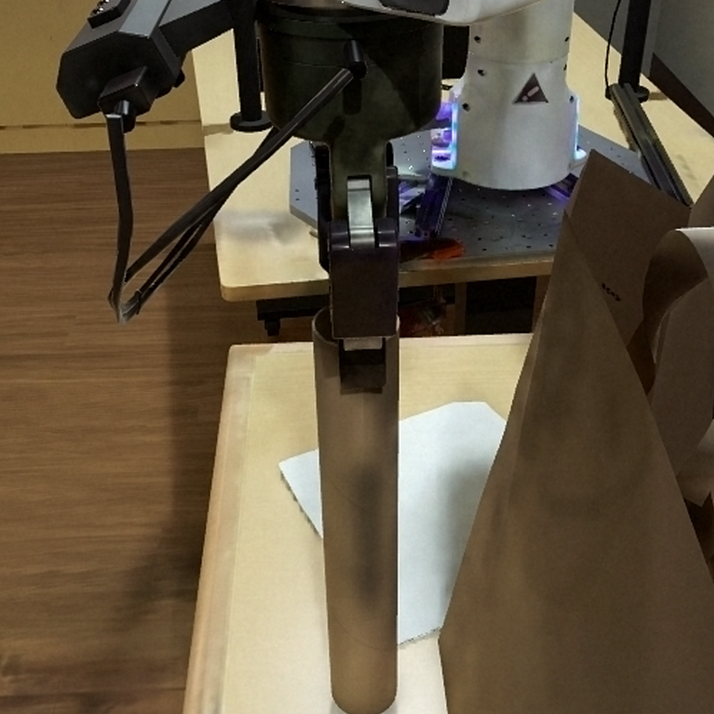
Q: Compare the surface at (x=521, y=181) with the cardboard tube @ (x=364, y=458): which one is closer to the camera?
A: the cardboard tube @ (x=364, y=458)
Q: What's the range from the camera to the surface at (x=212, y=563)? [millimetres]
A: about 704mm
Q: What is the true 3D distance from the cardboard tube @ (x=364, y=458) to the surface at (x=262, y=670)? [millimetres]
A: about 226mm
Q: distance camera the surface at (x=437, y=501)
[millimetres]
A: about 746mm
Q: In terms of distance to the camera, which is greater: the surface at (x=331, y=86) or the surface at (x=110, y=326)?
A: the surface at (x=110, y=326)
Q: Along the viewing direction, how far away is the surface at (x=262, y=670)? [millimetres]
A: about 628mm
